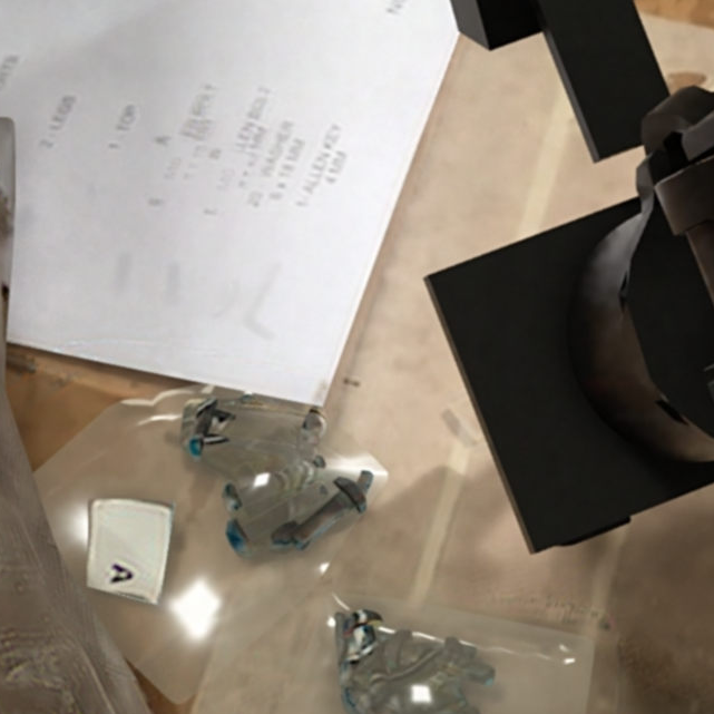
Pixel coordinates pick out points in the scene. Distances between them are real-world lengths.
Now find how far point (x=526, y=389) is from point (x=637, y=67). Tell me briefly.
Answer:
Approximately 7.4 cm.
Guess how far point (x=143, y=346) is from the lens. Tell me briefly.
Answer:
About 78.1 cm.
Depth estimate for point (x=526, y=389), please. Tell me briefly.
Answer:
Somewhere near 64.5 cm.
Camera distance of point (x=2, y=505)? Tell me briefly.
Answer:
Approximately 73.2 cm.
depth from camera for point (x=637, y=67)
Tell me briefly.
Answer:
64.1 cm from the camera.
